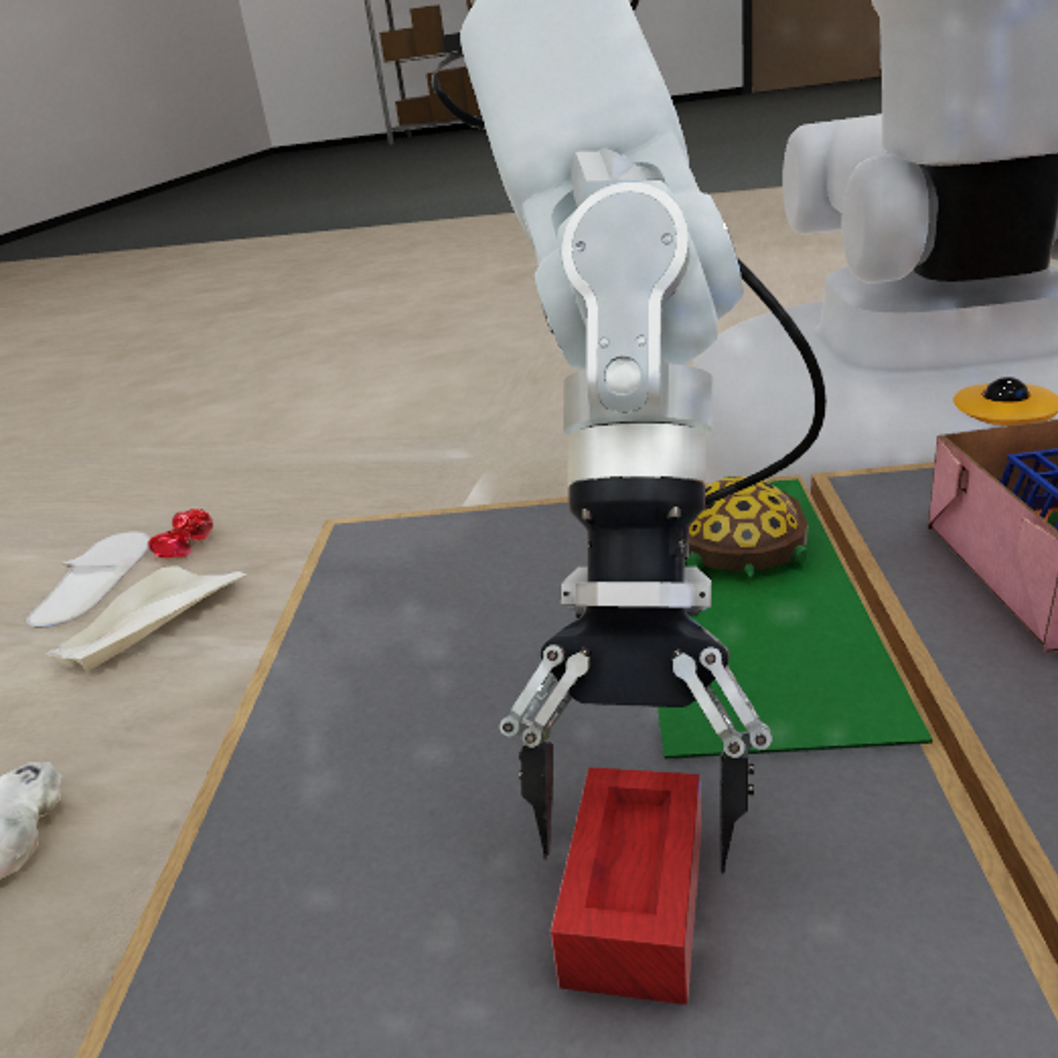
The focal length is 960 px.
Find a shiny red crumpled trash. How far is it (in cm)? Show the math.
Pixel: (161, 542)
Edges: (159, 557), (205, 510)
Size in the image = √((205 - 159)² + (557 - 510)²) = 66 px
Actual size ≈ 10.8 cm
Distance from the camera = focal length × actual size / size in the image = 960 × 10.8 / 66 = 157.1 cm
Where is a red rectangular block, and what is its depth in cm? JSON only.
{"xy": [637, 951], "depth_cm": 44.0}
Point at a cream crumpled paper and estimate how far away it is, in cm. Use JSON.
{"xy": [159, 598], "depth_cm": 136.9}
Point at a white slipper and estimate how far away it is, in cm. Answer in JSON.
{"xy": [94, 570], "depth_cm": 150.1}
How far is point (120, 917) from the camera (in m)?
0.87
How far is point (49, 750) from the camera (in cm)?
111.1
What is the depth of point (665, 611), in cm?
46.8
